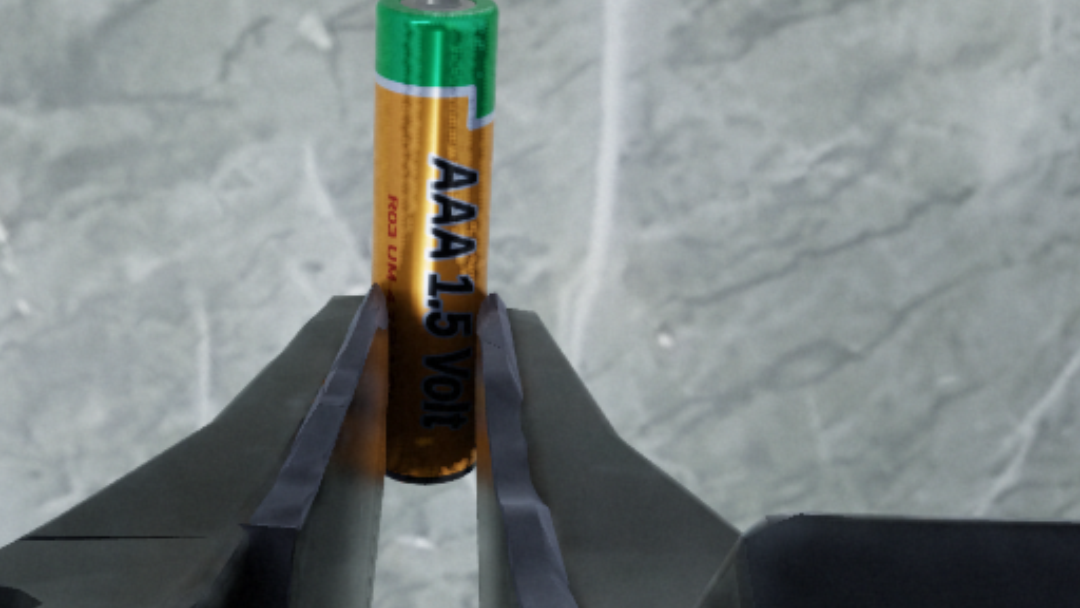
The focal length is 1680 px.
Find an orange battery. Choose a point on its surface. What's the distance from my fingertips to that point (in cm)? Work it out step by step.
Where the fingertips would meet: pixel (426, 279), depth ≈ 14.3 cm
Orange battery: pixel (414, 58), depth ≈ 13.4 cm
Forward = object depth − fingertip depth = 13.4 − 14.3 = -0.9 cm
Right of the fingertips ≈ 0.0 cm
Down from the fingertips ≈ -1.8 cm
Total distance = √(forward² + right² + down²) = √((-0.9)² + 0.0² + (-1.8)²) = 2.0 cm
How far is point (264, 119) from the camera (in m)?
0.212
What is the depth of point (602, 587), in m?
0.080
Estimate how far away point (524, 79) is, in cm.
21.1
